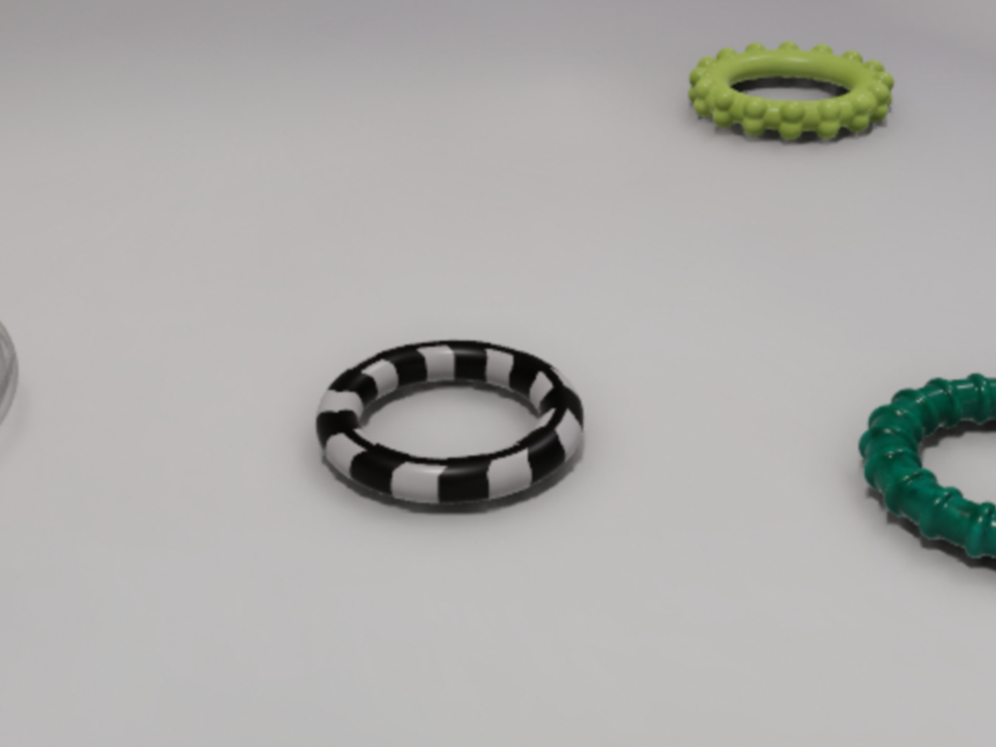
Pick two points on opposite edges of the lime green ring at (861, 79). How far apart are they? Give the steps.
Actual size: about 6.7 cm
Edge pixels: (687, 90), (891, 90)
Apparent size = 891 - 687 = 204 px
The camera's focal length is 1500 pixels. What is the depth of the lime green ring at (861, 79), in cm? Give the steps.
Depth = focal length * actual size / apparent size = 1500 * 6.7 / 204 = 49.3 cm
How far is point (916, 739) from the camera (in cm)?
25.4
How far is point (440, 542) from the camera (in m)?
0.308
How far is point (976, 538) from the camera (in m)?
0.289
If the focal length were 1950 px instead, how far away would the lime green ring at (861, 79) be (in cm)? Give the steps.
Depth = focal length * actual size / apparent size = 1950 * 6.7 / 204 = 64.0 cm
